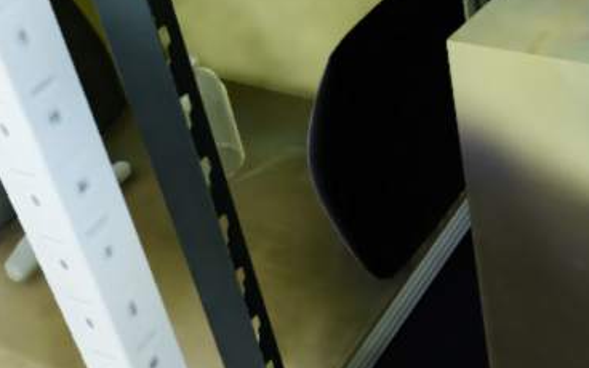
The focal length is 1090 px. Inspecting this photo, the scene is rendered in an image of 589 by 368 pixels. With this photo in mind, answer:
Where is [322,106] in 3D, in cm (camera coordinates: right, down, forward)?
(1.8, -5.1, 71.7)

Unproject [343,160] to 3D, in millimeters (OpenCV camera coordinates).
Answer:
(32, -15, 713)

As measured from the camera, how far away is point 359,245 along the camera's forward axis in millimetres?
754

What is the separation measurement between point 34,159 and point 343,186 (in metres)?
0.293

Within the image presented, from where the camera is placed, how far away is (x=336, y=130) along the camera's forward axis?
707mm

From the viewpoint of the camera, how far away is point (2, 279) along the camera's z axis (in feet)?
2.854

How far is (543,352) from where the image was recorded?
64.9cm

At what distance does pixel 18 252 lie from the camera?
865 millimetres

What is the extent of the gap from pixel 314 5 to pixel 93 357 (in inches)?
18.18

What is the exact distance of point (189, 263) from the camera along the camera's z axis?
54.8cm

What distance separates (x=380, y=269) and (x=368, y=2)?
244 mm

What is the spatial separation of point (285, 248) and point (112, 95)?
0.835 ft

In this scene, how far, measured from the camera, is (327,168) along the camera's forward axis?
28.53 inches

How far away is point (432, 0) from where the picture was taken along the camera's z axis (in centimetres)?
74.2

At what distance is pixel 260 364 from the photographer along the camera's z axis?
1.881 ft

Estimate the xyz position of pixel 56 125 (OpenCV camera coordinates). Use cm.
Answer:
(-9.8, -2.4, 46.6)

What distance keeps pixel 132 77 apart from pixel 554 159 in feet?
0.704
